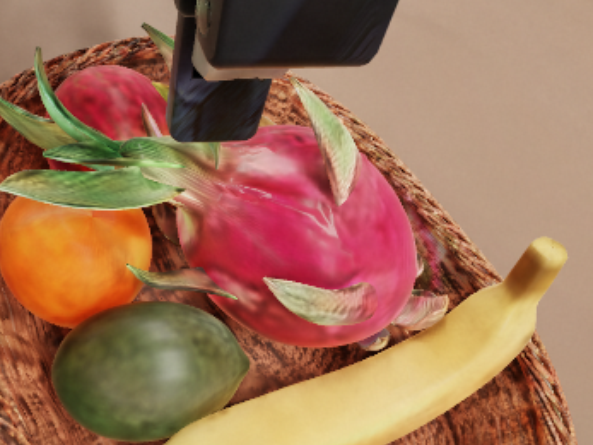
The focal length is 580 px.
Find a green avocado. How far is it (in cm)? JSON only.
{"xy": [108, 372], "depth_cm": 22.5}
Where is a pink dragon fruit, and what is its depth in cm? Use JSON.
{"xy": [298, 271], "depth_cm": 24.0}
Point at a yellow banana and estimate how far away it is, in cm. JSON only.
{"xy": [289, 430], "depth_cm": 24.0}
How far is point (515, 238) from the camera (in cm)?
40.8
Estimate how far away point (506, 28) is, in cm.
55.4
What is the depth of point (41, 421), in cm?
23.6
